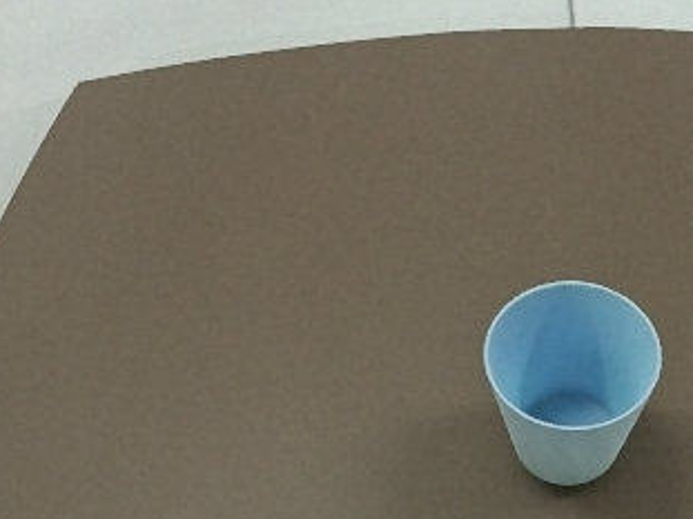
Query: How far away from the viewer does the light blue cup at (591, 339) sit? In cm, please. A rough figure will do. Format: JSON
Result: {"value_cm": 35}
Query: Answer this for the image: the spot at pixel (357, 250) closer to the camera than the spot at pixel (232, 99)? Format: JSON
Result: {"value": true}
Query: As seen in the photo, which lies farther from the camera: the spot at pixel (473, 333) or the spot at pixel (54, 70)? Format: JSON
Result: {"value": "spot at pixel (54, 70)"}
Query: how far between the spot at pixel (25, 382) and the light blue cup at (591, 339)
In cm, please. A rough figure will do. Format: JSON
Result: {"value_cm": 37}
